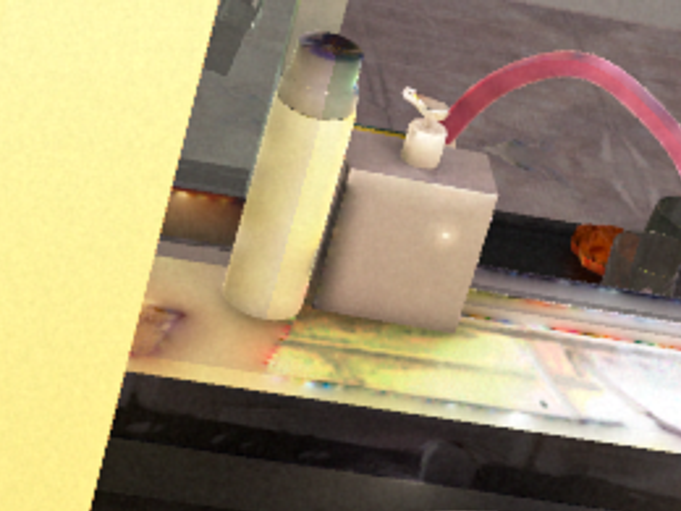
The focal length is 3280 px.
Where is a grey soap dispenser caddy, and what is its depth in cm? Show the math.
Position in the image: (399, 268)
Endpoints: (380, 319), (442, 102)
Size in the image = sqrt((442 - 380)^2 + (319 - 102)^2) = 226 px
Actual size ≈ 16.9 cm
Distance from the camera = focal length * actual size / size in the image = 3280 * 16.9 / 226 = 245.3 cm
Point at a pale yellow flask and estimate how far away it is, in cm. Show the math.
Position in the image: (278, 200)
Endpoints: (246, 199), (324, 220)
Size in the image = sqrt((324 - 246)^2 + (220 - 199)^2) = 81 px
Actual size ≈ 5.8 cm
Distance from the camera = focal length * actual size / size in the image = 3280 * 5.8 / 81 = 234.9 cm
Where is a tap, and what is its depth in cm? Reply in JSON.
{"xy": [645, 100], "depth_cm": 257.3}
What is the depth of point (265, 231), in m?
2.359
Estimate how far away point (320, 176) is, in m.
2.335
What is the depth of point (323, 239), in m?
2.423
